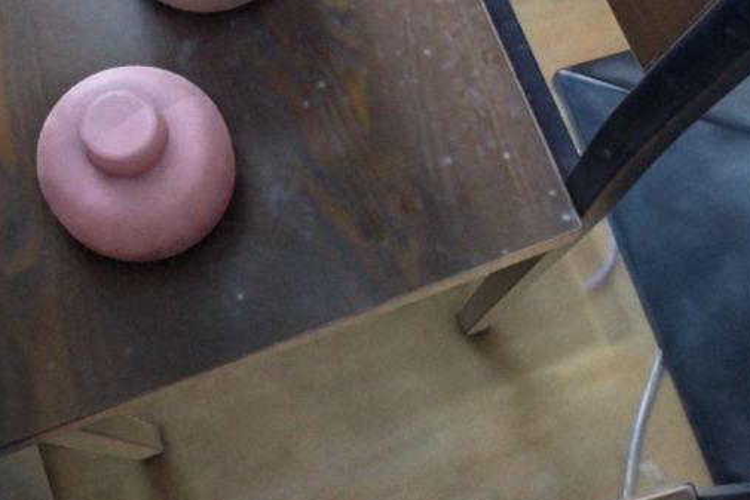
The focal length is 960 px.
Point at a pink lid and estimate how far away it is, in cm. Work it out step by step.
Pixel: (134, 183)
Edge pixels: (66, 92), (207, 233)
Span in the image = sqrt((207 - 66)**2 + (233 - 92)**2) = 199 px
Physical span ~ 10.7 cm
Depth = focal length * physical span / span in the image = 960 * 10.7 / 199 = 51.6 cm
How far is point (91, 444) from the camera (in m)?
0.69
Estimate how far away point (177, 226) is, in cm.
51.3
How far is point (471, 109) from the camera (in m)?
0.58
